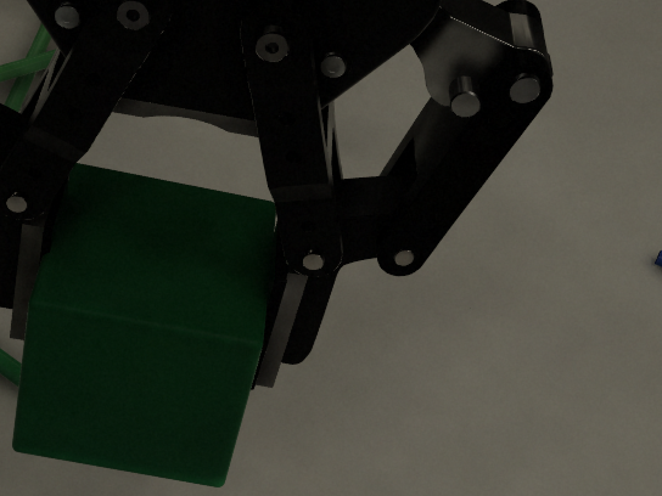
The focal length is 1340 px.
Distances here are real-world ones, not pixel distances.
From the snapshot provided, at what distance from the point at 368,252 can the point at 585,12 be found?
58.0 cm

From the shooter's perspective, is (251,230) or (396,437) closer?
(251,230)

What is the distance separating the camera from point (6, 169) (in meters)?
0.270

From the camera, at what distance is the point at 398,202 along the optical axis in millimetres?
285

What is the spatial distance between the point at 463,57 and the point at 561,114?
1.608ft

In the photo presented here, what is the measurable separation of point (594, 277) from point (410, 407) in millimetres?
138

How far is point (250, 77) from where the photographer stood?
0.811 feet

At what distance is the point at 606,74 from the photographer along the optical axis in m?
0.777

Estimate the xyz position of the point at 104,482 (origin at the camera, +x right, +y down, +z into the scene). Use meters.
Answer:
(-0.081, 0.084, 0.479)

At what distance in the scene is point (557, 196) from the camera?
0.675 metres

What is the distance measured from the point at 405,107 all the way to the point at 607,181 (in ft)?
0.366

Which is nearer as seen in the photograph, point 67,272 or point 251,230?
point 67,272

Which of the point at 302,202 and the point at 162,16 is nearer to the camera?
the point at 162,16

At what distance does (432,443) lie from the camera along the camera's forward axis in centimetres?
52.9

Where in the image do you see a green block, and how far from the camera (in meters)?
(113, 339), 0.282 meters

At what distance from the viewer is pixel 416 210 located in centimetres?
27.3

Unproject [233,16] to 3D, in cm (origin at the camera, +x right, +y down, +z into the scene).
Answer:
(-1.8, -4.3, 24.7)

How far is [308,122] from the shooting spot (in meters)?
0.254
